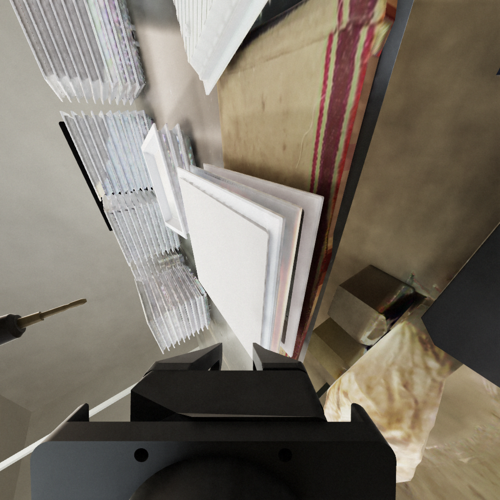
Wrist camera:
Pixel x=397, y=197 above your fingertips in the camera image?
Yes.
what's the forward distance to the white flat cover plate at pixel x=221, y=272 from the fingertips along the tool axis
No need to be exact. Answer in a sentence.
The white flat cover plate lies ahead of the gripper tips, along the gripper axis, by 7 cm.
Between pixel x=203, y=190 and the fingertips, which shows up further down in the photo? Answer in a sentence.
In the photo, the fingertips appear further down.
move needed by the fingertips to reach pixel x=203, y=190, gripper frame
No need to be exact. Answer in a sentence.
In the end effector's own frame, reaching pixel x=203, y=190 takes a move of 4 cm left, 14 cm up and 4 cm forward.
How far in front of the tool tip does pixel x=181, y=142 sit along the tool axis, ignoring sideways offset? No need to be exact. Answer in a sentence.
Along the tool axis, pixel x=181, y=142 sits beyond the tool tip by 19 cm.
